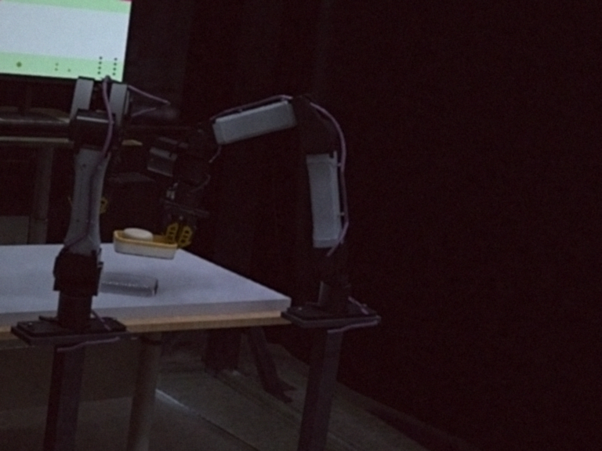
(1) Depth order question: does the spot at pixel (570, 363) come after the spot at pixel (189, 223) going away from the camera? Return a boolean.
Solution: true
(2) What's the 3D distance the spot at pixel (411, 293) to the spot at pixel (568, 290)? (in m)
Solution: 0.62
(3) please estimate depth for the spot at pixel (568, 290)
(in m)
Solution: 3.66
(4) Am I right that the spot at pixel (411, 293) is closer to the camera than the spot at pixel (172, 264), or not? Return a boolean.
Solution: false
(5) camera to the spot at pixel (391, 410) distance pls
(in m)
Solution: 4.56
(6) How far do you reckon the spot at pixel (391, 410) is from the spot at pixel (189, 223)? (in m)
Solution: 1.64
